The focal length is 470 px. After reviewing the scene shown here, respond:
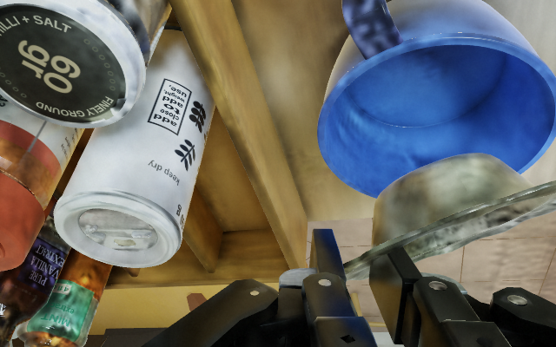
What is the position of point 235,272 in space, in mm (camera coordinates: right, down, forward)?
(-31, 74, 351)

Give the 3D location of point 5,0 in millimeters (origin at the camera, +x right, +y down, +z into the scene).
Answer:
(-78, -50, 136)

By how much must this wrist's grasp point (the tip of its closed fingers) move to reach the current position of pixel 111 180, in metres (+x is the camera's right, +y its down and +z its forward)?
(-0.087, -0.027, 0.002)

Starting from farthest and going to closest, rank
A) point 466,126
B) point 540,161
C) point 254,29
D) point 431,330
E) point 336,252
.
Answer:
point 540,161 > point 466,126 > point 254,29 > point 336,252 > point 431,330

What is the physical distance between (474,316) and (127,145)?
0.135m

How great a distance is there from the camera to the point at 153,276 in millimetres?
367

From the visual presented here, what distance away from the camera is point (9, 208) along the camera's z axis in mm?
187

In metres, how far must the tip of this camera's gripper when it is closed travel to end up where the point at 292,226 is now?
0.148

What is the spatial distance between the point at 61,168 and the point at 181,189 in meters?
0.073

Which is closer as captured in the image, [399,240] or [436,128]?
[399,240]

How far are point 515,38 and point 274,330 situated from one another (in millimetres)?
153

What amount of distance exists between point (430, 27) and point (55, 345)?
0.293 meters

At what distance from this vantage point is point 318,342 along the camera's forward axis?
0.315 feet

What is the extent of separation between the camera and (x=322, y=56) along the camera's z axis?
0.840 feet

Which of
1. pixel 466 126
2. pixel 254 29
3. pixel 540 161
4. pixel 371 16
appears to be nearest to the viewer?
pixel 371 16

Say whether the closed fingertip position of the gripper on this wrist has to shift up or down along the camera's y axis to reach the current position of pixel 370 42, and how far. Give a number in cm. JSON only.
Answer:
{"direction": "up", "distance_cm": 8.1}

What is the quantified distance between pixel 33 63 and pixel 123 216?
0.061 meters

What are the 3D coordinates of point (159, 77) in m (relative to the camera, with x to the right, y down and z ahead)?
(-0.053, -0.043, 0.212)

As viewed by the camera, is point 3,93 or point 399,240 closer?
point 399,240

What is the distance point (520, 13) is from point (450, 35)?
0.073 metres

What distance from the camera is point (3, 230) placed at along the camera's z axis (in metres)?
0.184

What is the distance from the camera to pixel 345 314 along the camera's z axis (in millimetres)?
110

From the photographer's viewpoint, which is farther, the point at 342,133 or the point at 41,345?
the point at 41,345

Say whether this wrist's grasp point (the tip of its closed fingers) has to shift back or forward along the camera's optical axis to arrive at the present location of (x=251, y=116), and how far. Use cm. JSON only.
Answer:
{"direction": "forward", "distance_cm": 7.8}

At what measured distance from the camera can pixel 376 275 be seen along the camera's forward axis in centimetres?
16.2

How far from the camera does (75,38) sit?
144 mm

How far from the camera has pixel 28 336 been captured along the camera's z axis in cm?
31.0
